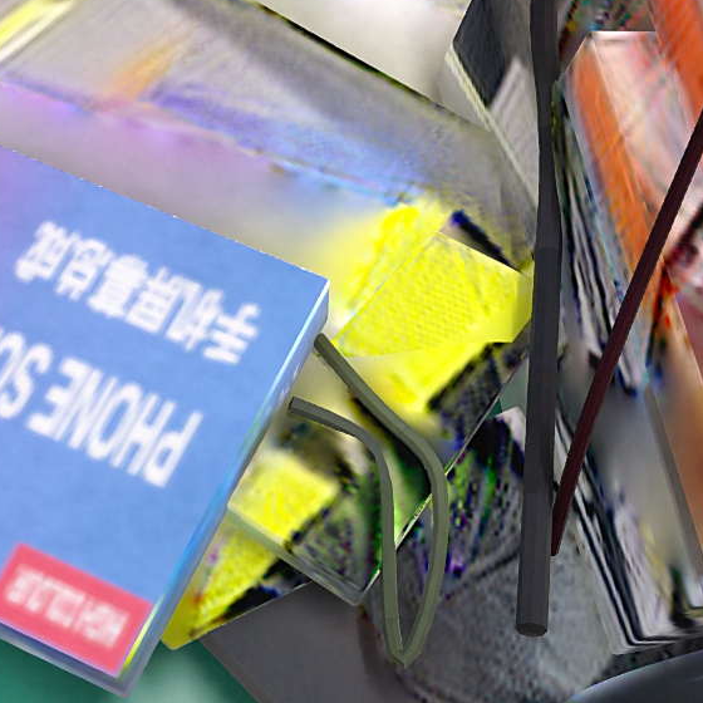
What is the distance between the camera and the spot at (54, 214) in centimetres?
34.0 cm
What is the Euclidean distance between the spot at (54, 214) and the yellow pack near (483, 296) in centimetres?
11.9 cm
Could you estimate how far the spot at (265, 3) is from the camera in centimetres?
43.5 cm
